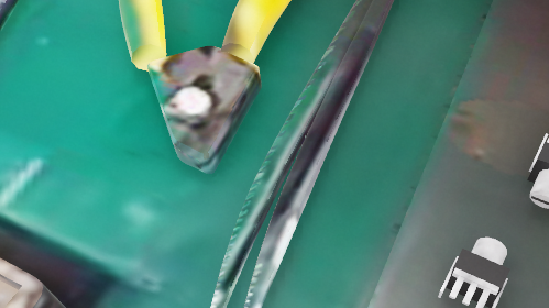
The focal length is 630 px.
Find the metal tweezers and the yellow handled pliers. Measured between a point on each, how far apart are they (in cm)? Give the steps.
Metal tweezers: at (310, 135), depth ≈ 14.6 cm
Yellow handled pliers: at (230, 81), depth ≈ 15.4 cm
Offset in the image plane ≈ 2.4 cm
Depth offset = 15.4 - 14.6 = 0.8 cm
Total distance = √(offset in the image plane² + depth offset²) = √(2.4² + 0.8²) = 2.5 cm
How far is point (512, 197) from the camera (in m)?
0.139
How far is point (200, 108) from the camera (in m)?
0.150
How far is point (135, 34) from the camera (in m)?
0.160
